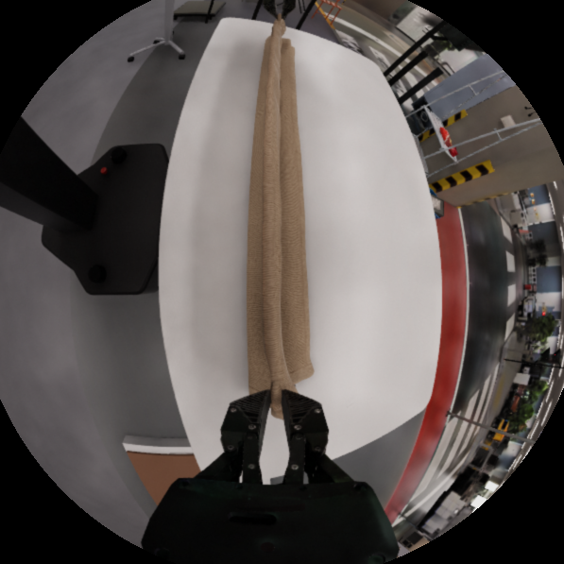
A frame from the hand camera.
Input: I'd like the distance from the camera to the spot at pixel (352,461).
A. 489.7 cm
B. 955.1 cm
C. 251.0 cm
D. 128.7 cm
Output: D
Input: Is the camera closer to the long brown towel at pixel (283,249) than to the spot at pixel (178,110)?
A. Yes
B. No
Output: A
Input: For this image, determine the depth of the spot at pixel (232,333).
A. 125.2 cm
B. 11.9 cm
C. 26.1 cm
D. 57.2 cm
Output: C
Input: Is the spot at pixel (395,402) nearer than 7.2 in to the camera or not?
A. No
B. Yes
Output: A
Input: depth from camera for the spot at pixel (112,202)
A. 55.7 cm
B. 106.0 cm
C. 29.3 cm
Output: A
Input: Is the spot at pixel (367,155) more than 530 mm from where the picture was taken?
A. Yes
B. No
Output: B
